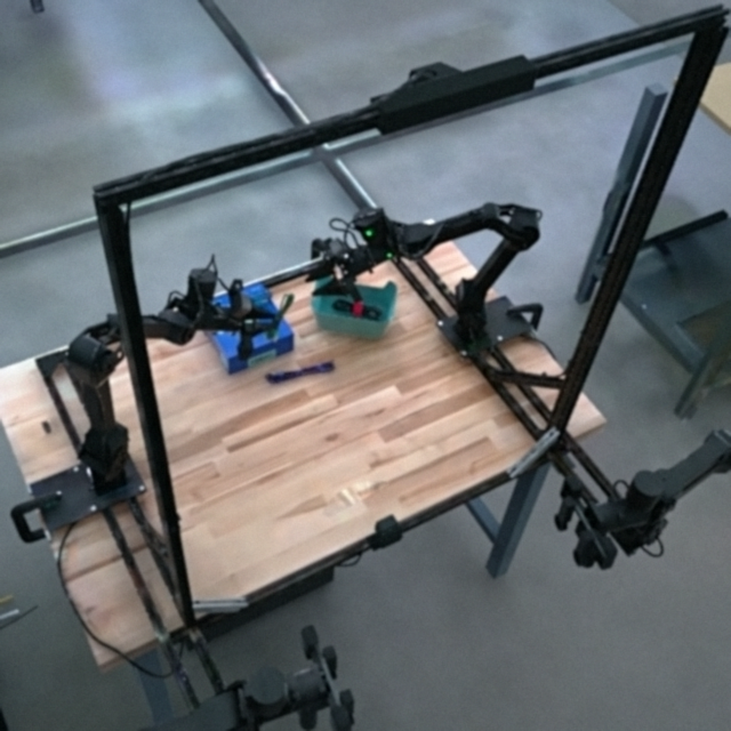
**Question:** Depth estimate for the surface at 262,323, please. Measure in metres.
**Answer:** Approx. 2.01 meters.

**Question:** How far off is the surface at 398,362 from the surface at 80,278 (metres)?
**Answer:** Approx. 1.68 meters.

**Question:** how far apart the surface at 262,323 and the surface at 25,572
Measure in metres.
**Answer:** Approx. 1.25 meters.

